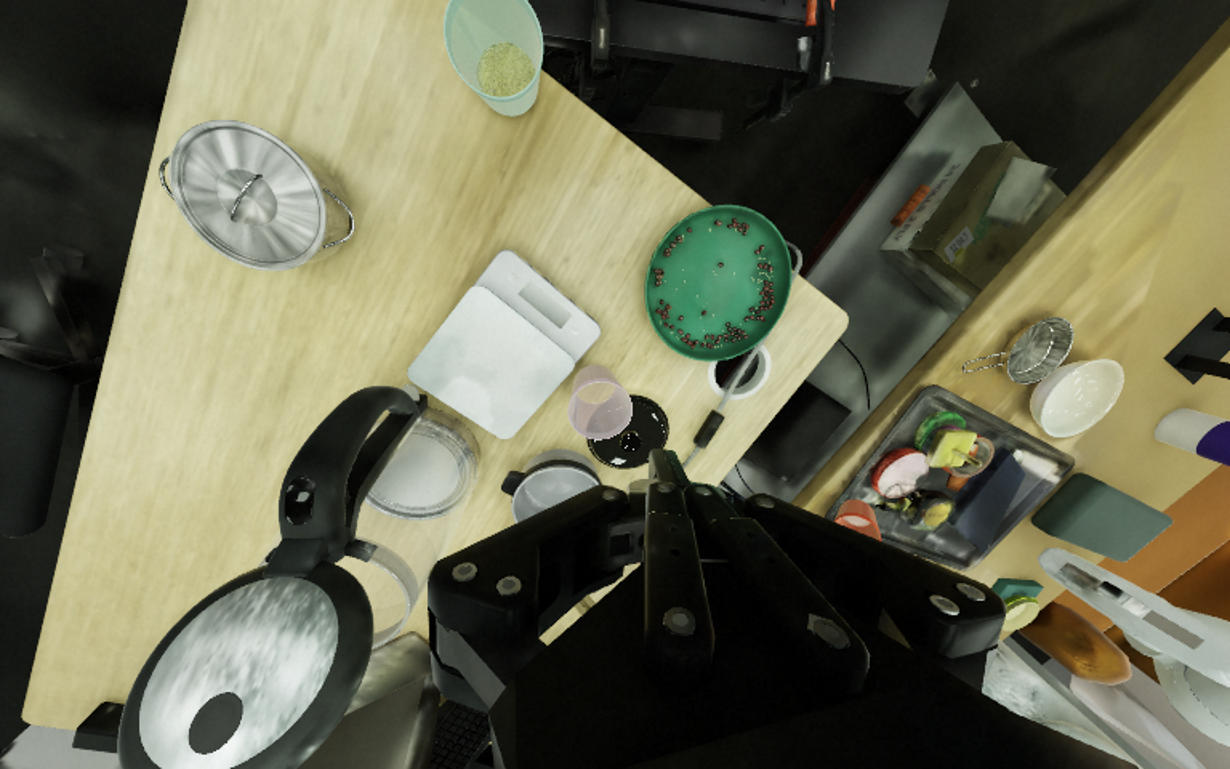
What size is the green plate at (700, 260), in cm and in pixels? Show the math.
Actual size ~ 18.8 cm
Edge pixels: (661, 339), (774, 226)
Apparent size = sqrt((774 - 661)**2 + (339 - 226)**2) = 160 px
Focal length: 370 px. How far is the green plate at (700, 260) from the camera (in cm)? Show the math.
Depth = focal length * actual size / apparent size = 370 * 18.8 / 160 = 43.5 cm
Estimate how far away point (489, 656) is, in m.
0.07
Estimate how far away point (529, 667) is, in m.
0.06
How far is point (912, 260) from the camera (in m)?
1.15
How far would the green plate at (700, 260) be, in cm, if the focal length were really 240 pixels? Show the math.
Depth = focal length * actual size / apparent size = 240 * 18.8 / 160 = 28.2 cm
